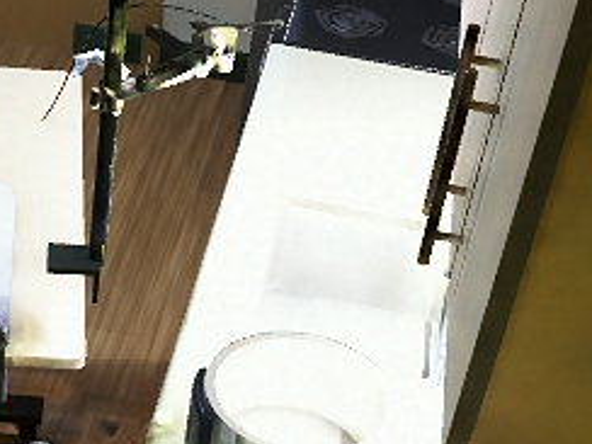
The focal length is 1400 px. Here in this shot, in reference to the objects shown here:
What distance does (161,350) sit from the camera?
3525 millimetres

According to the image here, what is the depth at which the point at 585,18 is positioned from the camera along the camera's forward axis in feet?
3.041

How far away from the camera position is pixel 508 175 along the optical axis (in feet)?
3.572

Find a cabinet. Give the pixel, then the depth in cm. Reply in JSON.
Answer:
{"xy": [564, 54], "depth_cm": 94.2}

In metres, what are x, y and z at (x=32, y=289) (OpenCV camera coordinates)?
(-0.410, 0.105, 2.156)

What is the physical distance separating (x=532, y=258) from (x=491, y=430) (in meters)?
0.166

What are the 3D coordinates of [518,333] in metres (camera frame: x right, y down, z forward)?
(0.168, 0.085, 1.071)

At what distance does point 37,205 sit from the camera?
2357 millimetres

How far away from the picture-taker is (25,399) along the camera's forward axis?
3.151 m

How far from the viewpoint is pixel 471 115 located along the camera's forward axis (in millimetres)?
1476

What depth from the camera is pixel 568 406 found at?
1101 mm

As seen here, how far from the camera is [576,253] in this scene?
3.375 feet
